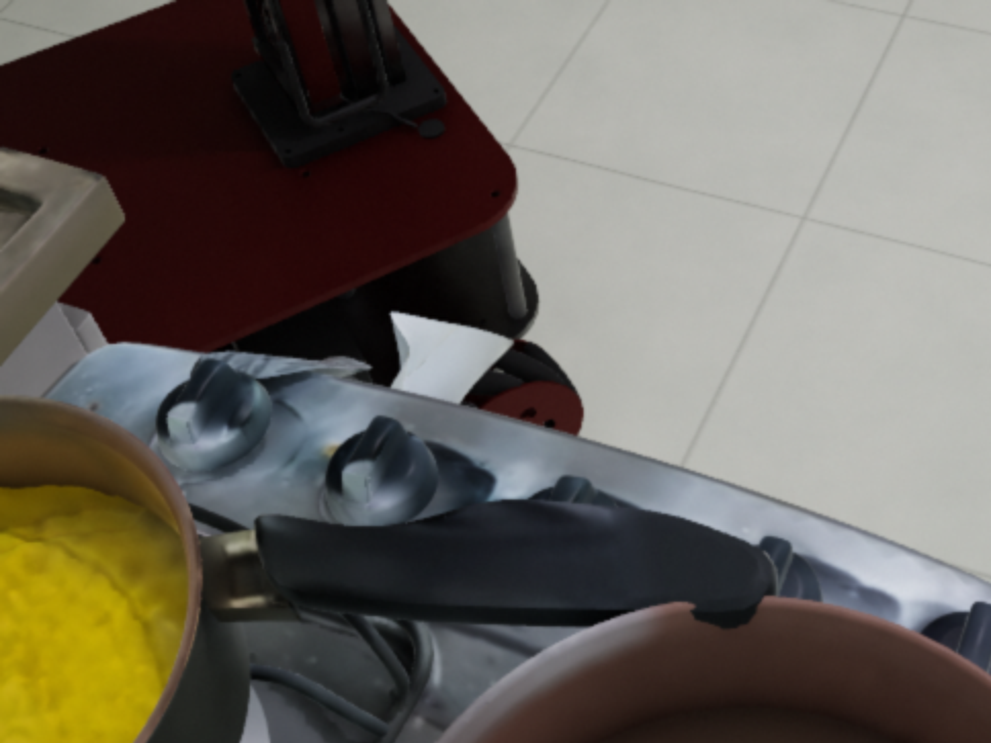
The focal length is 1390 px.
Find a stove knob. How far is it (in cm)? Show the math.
Pixel: (392, 465)
Edges: (334, 515), (423, 444)
Apparent size = √((423 - 334)² + (515 - 444)²) = 114 px
Real size ≈ 4.5 cm
Distance = focal length × real size / apparent size = 1390 × 4.5 / 114 = 54.9 cm
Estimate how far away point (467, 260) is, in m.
1.627
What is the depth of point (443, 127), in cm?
148.6
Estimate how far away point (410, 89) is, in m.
1.507
